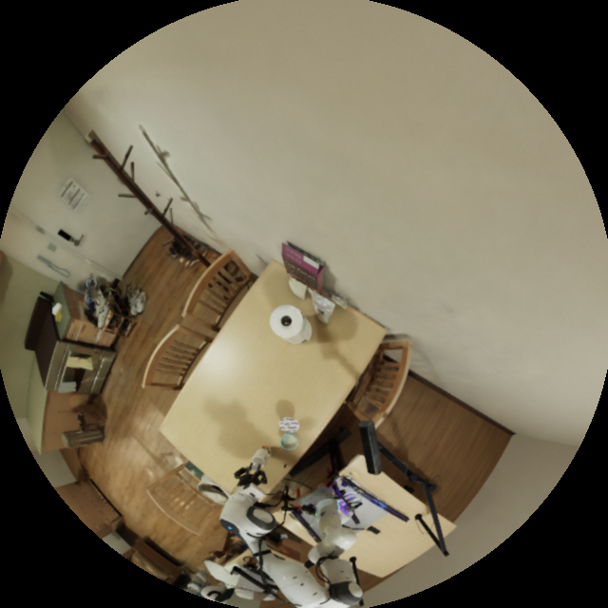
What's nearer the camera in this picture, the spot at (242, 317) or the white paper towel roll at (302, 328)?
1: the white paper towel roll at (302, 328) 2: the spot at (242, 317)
1: the white paper towel roll at (302, 328)

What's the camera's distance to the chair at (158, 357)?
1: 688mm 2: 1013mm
2: 1013mm

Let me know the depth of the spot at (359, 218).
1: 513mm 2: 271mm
1: 513mm

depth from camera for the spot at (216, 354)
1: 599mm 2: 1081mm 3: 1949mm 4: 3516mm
2: 1081mm

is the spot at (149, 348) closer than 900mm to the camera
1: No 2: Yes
1: No

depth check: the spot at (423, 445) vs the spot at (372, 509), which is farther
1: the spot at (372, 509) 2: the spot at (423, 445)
2: the spot at (423, 445)

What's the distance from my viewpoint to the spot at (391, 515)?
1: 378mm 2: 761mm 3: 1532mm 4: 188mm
2: 761mm

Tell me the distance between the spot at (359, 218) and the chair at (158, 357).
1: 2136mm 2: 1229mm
2: 1229mm

